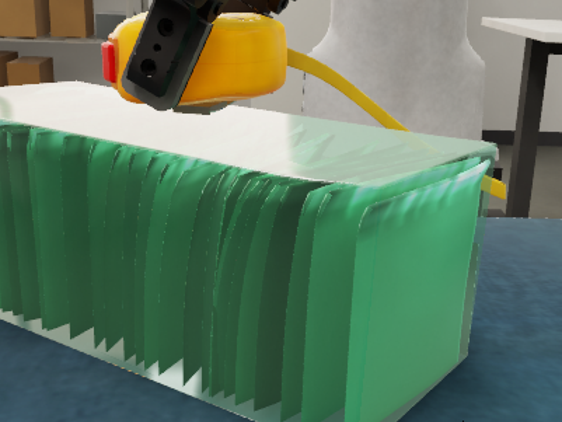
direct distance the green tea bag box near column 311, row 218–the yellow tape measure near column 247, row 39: 9.2cm
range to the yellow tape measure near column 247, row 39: 30.7cm
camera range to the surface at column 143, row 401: 29.8cm
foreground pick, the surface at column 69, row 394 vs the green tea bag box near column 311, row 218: the green tea bag box near column 311, row 218
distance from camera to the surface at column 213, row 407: 29.4cm
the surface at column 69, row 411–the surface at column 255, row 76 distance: 14.4cm
